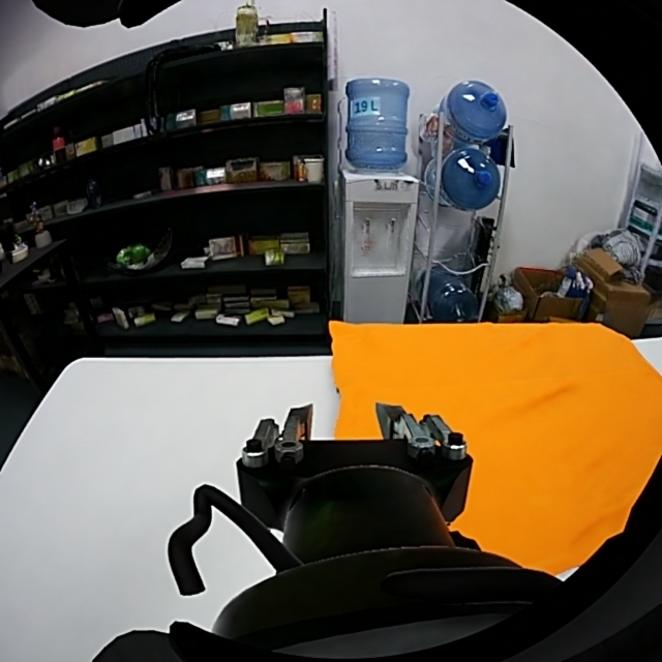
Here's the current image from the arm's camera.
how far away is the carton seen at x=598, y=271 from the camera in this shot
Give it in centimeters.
141.6
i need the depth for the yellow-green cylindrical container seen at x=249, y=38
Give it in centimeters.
88.1
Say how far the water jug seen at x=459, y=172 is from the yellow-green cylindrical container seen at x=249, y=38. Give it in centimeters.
101.6
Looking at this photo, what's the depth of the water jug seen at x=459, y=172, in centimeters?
116.3
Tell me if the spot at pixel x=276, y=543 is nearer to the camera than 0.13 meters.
Yes.
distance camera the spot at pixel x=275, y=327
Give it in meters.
1.710
